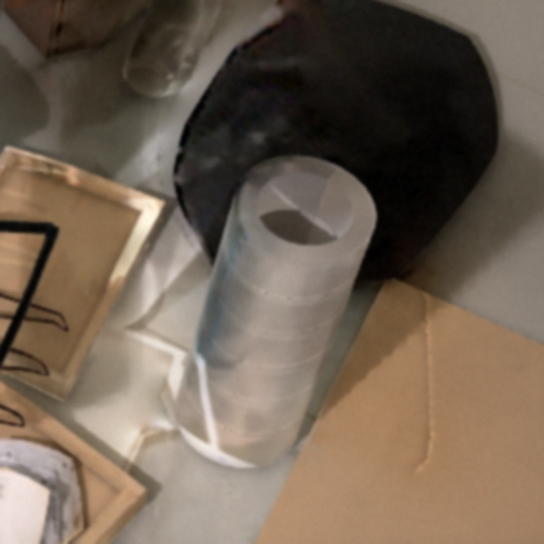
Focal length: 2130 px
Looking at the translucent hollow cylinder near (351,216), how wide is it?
0.11 m.
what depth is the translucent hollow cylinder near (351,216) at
1.73 m.
